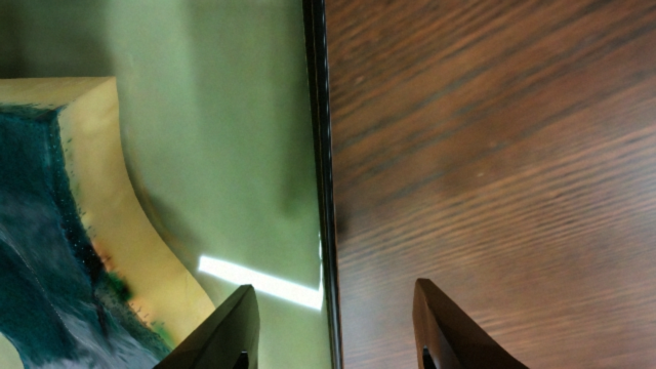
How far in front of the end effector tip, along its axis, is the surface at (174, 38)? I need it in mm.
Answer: 24
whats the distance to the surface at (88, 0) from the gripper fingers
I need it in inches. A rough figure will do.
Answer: 4
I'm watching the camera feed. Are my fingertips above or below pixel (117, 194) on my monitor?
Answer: below
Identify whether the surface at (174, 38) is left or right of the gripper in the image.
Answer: left
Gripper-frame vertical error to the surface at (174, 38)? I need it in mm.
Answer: up by 62
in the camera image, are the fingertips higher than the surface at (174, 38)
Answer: no
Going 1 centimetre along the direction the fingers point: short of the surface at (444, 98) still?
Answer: yes
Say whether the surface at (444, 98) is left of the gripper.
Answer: no
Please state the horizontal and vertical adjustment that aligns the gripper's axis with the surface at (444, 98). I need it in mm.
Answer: right by 27, up by 48
